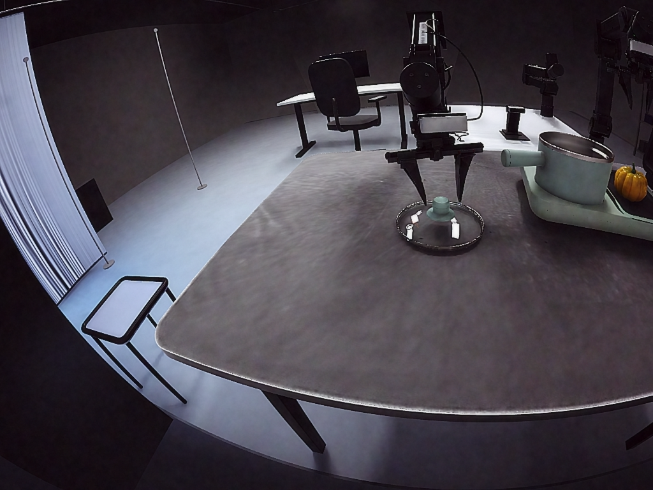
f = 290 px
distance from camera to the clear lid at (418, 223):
46 centimetres
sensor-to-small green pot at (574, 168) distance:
34 centimetres
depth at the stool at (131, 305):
92 centimetres
